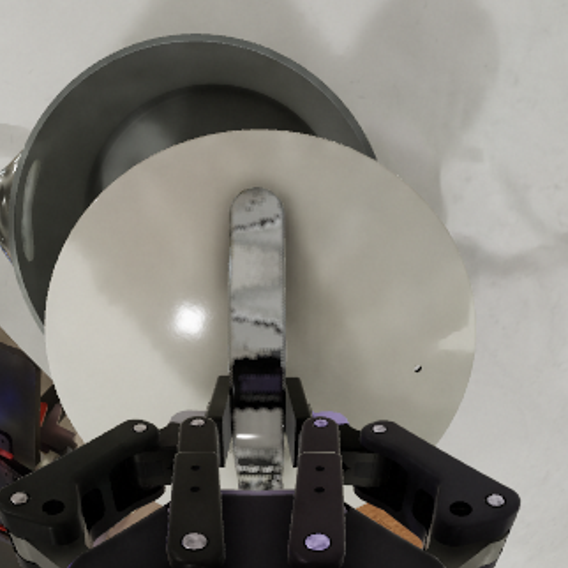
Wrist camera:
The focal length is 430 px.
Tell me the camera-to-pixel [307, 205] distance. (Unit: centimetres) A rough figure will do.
18 centimetres
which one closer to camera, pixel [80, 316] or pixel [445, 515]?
pixel [445, 515]
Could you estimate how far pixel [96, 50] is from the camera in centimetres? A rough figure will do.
27 centimetres
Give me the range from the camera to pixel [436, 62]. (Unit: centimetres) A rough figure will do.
28 centimetres
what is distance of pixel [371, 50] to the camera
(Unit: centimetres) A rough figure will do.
28 centimetres
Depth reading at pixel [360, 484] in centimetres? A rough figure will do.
13 centimetres
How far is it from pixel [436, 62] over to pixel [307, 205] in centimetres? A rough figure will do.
21 centimetres
